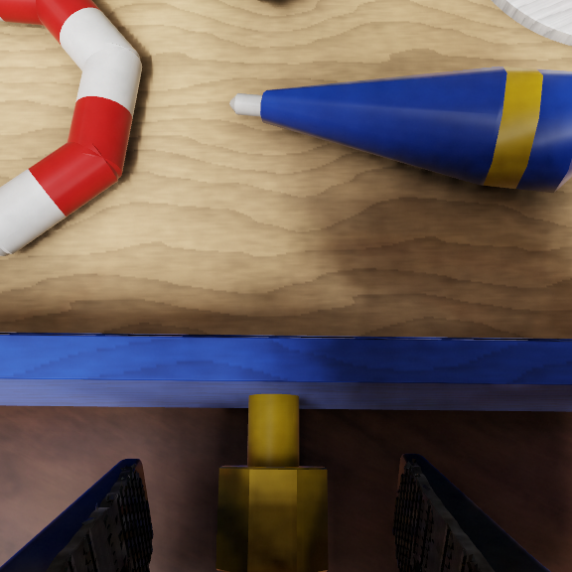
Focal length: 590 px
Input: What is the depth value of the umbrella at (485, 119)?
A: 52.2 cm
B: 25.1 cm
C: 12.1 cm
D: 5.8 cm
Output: C: 12.1 cm
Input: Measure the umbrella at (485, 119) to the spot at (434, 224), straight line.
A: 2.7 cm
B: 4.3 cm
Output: A: 2.7 cm
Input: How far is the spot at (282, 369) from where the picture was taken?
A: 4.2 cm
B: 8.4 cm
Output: B: 8.4 cm
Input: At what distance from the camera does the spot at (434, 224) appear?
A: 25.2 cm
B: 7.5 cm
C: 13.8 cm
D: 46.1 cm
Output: C: 13.8 cm
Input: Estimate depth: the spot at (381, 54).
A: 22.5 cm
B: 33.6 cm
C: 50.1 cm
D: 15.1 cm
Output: D: 15.1 cm
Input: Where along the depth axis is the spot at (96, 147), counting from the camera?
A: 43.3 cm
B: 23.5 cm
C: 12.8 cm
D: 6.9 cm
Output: C: 12.8 cm
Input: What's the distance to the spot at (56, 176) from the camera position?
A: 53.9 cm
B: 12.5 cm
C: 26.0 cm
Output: B: 12.5 cm
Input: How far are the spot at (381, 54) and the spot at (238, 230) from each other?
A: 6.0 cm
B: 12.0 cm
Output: A: 6.0 cm
